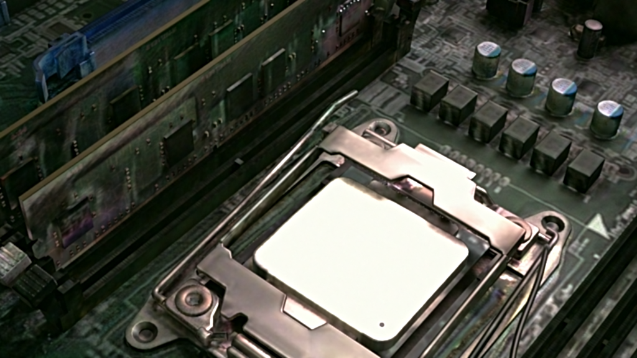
the ram module at x=77, y=203 distance to camera (centimetres): 23.7
real distance the spot at x=504, y=6 to the spot at x=428, y=353 (centimetres): 14.3
the spot at x=135, y=325 or the spot at x=125, y=18 in front: spot at x=135, y=325
viewer distance to the spot at x=80, y=284 (centimetres): 23.4
lens-to-spot at x=504, y=6 distance (centimetres): 32.5
the spot at x=428, y=353 distance to camera (centimetres): 22.5
estimated 3D distance, the ram module at x=77, y=203 to the spot at x=135, y=325 (centimetres): 3.2
